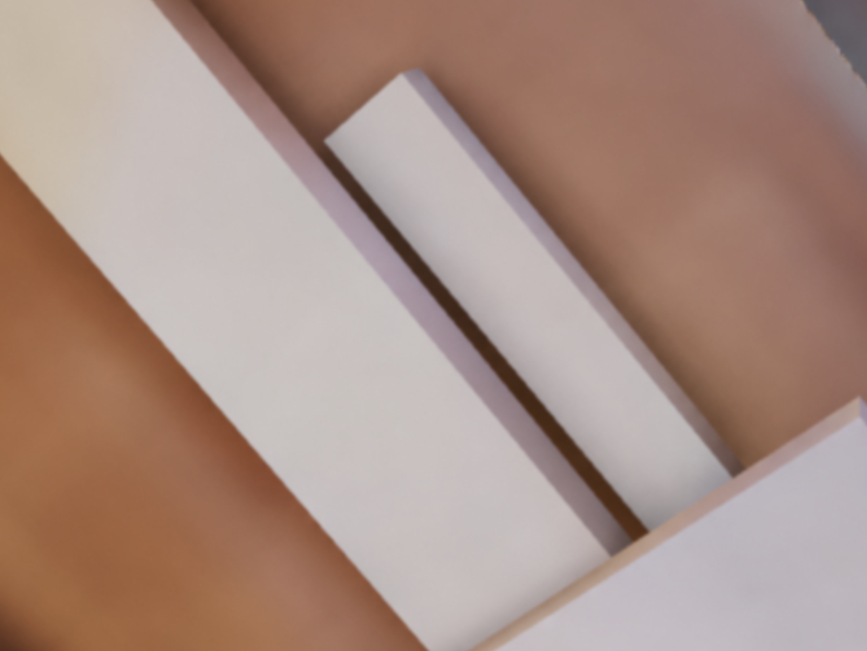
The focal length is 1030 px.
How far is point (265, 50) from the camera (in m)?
0.299
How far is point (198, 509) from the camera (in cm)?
38.9
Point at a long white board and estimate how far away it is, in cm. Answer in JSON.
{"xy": [300, 354], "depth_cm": 30.1}
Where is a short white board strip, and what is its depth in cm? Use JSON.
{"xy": [398, 150], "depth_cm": 29.0}
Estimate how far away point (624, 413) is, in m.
0.304
